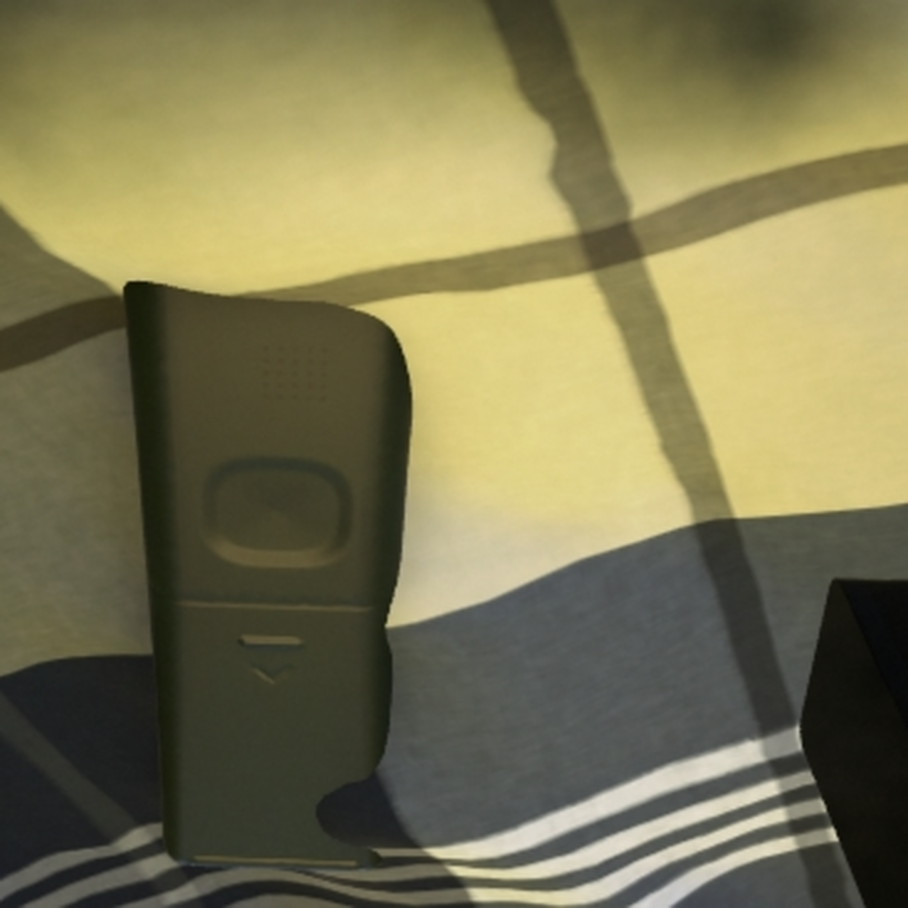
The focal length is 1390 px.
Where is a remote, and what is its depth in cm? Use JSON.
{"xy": [307, 692], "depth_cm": 26.6}
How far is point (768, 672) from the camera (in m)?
0.277
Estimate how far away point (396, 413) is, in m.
0.228
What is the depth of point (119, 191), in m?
0.191
